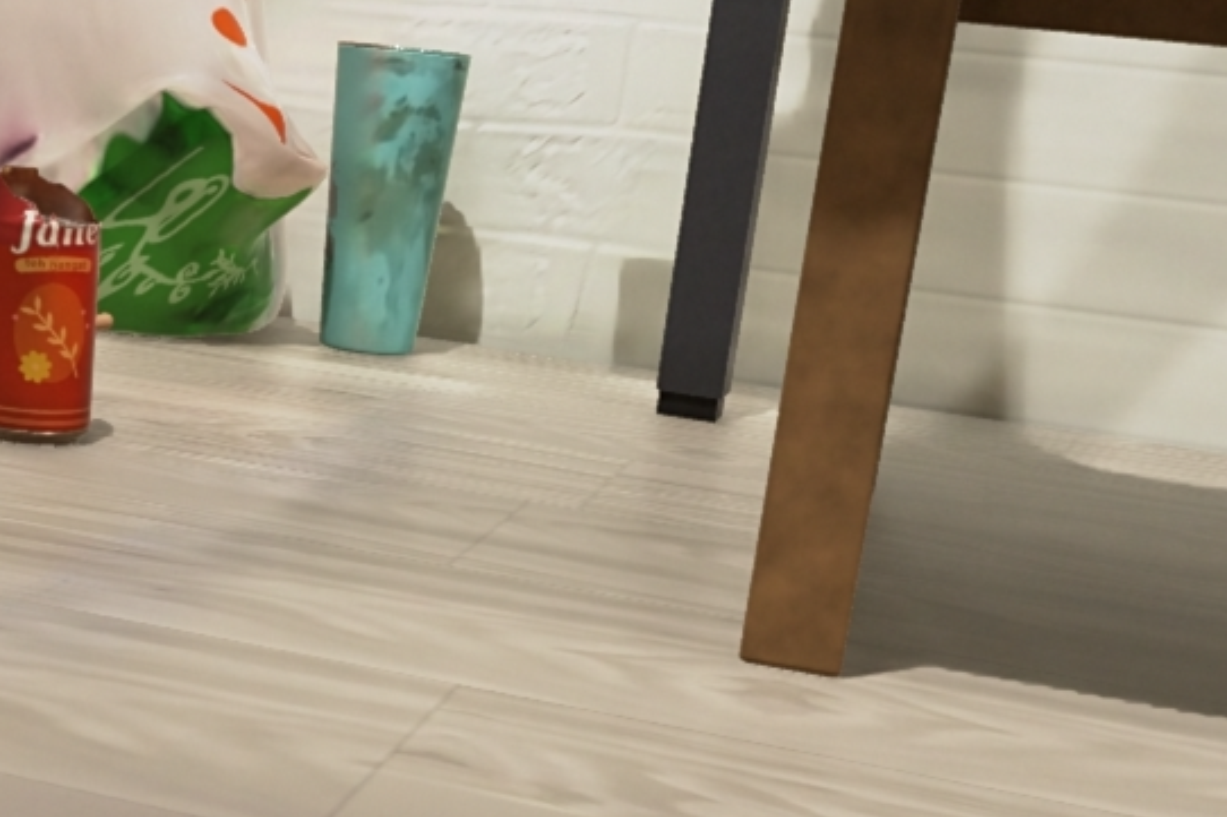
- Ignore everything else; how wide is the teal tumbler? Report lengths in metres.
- approximately 0.08 m
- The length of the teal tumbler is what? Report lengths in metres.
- approximately 0.21 m
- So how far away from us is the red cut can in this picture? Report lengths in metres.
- approximately 0.91 m
